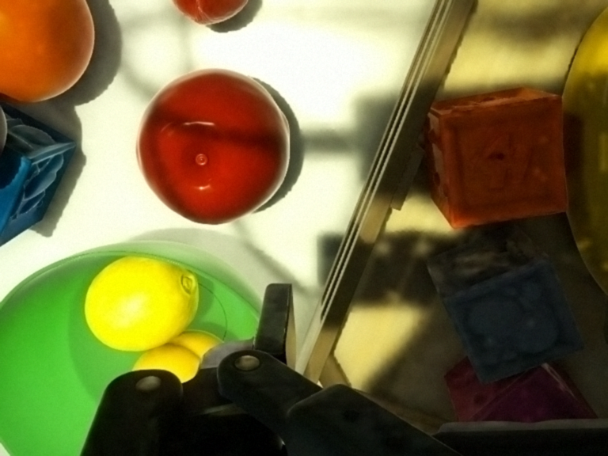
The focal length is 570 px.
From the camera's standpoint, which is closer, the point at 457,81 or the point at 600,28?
the point at 600,28

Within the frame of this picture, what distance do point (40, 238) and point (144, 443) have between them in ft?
0.927

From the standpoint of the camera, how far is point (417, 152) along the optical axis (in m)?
0.261

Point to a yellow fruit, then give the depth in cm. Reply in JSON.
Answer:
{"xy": [121, 318], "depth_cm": 28.9}

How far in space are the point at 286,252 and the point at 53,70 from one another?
0.508ft

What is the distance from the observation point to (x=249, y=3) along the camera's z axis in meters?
0.295

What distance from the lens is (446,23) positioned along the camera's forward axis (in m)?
0.244

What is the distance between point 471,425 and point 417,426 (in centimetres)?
27.4

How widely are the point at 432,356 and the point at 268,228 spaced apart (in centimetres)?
12.7

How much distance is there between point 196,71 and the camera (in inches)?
10.53

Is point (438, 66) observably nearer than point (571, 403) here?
Yes

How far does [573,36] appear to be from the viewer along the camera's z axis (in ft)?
0.950

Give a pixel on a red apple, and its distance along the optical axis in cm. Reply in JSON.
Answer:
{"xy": [218, 138], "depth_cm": 24.6}

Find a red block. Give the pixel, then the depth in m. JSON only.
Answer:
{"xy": [488, 176], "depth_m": 0.262}

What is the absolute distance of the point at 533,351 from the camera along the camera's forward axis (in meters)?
0.286

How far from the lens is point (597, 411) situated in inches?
13.91

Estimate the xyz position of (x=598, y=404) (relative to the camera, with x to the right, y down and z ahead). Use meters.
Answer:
(0.182, 0.109, 0.352)

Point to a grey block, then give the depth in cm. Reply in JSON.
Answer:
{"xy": [500, 302], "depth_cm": 27.8}

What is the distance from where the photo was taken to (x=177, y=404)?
0.104 m

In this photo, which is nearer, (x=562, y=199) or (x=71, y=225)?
(x=562, y=199)

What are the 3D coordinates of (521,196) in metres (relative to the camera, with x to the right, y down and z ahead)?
(0.101, -0.015, 0.265)
